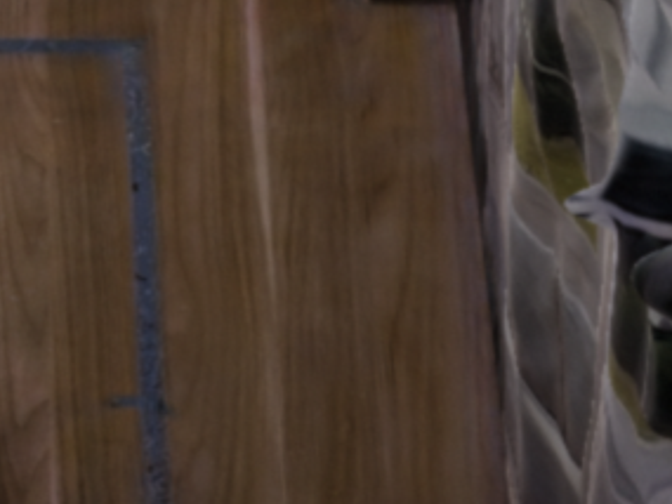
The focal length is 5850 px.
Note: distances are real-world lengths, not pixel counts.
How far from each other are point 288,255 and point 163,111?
206 mm

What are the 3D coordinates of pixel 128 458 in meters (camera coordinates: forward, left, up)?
(4.469, 0.158, -0.158)

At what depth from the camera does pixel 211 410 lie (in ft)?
14.810

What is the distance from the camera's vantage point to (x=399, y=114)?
480.3cm

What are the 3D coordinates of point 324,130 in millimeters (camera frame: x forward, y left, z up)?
(4783, 10, 99)

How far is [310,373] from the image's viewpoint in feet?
14.934

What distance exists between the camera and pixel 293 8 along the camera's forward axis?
4.907m

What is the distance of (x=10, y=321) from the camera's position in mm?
4587

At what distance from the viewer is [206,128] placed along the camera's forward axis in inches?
188.19

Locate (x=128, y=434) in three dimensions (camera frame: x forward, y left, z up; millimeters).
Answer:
(4490, 159, -140)

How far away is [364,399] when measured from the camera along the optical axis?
4.531 meters

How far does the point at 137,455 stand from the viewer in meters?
4.472

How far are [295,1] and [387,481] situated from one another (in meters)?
0.601

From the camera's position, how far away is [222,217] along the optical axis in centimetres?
469.3

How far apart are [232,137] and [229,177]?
52 mm
